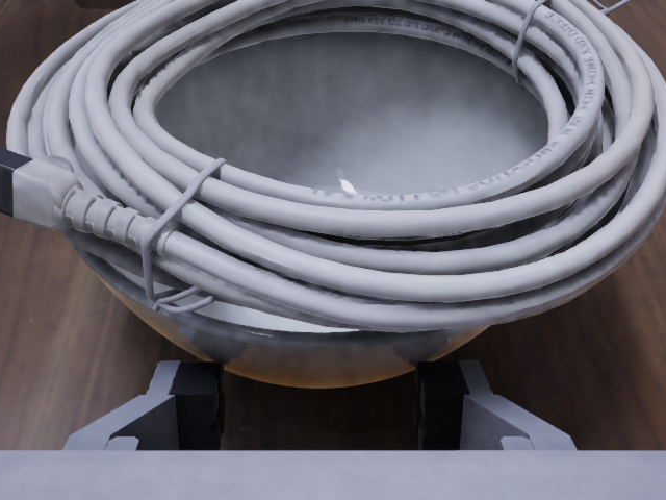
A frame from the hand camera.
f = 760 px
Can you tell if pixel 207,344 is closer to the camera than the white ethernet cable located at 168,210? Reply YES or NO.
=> NO
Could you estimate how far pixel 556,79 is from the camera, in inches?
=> 8.1in
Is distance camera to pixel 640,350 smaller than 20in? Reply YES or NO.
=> YES
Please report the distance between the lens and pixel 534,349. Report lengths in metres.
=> 0.248m
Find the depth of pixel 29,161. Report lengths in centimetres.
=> 14.5cm
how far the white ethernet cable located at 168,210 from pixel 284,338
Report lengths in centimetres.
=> 3.5cm
